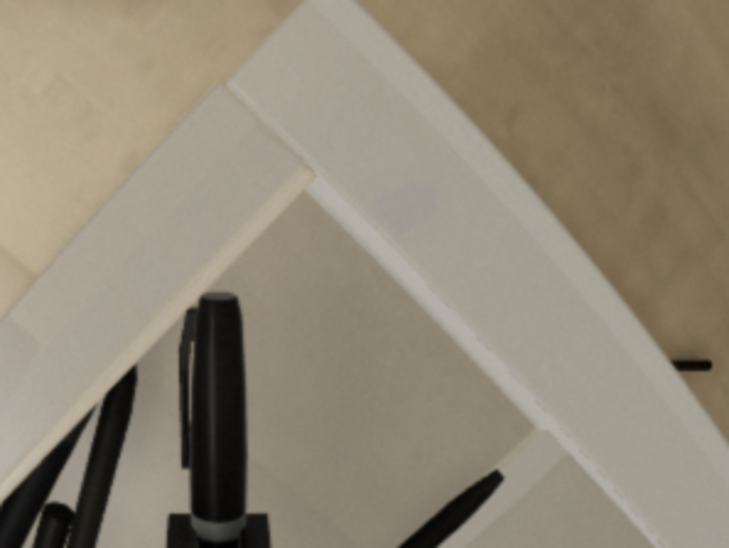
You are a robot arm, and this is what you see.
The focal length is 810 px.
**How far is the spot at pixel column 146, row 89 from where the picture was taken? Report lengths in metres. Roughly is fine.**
Approx. 0.18 m.

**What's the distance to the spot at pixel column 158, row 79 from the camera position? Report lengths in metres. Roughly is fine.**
Approx. 0.18 m.

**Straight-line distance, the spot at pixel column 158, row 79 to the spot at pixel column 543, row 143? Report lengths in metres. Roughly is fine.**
Approx. 0.10 m.

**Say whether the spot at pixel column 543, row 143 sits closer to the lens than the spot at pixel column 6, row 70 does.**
No.

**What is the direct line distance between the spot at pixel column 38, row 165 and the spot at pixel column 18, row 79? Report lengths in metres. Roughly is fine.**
Approx. 0.02 m.

